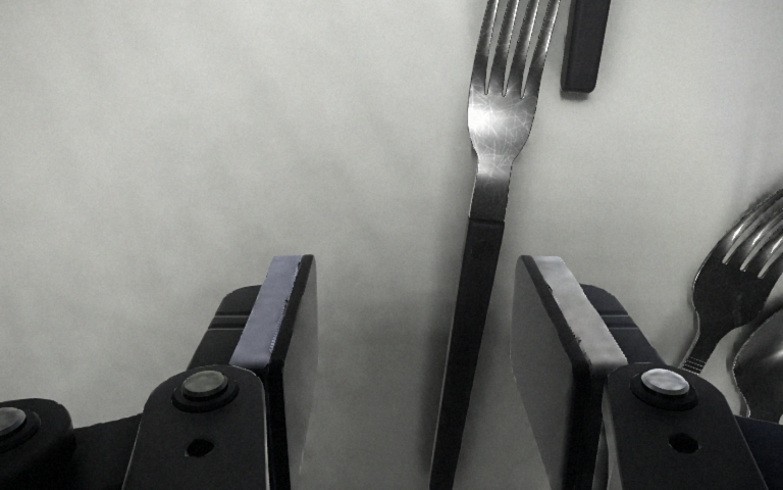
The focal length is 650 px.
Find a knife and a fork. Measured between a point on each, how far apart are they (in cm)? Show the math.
Knife: at (581, 48), depth ≈ 18.3 cm
Fork: at (501, 127), depth ≈ 19.9 cm
Difference in the image plane ≈ 2.8 cm
Depth difference = 19.9 − 18.3 = 1.6 cm
Total distance = √(difference in the image plane² + depth difference²) = √(2.8² + 1.6²) = 3.2 cm
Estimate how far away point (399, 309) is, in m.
0.226
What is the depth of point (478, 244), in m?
0.204
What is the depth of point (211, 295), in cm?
22.5
